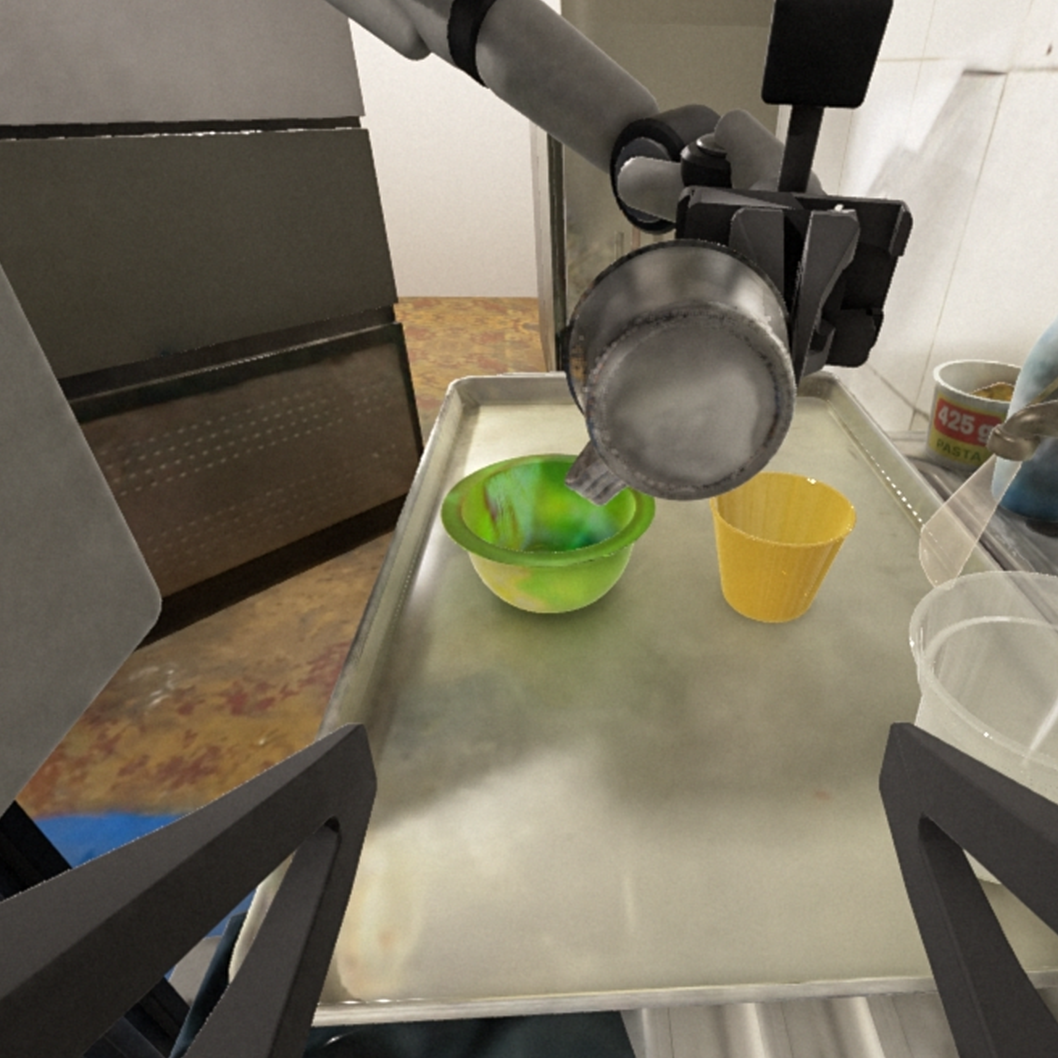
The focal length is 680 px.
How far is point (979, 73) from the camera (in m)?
0.791
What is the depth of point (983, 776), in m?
0.087
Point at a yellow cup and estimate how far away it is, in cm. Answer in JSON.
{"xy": [781, 547], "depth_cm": 39.2}
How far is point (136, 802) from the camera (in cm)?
123.1
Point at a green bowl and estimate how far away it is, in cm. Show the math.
Location: (505, 495)
Edges: (459, 482), (622, 572)
Size in pixels = √((622 − 459)² + (572 − 482)²) = 186 px
Physical size ≈ 13.0 cm
Depth = focal length × physical size / size in pixels = 680 × 13.0 / 186 = 47.5 cm
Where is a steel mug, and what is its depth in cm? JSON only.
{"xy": [655, 334], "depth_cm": 20.5}
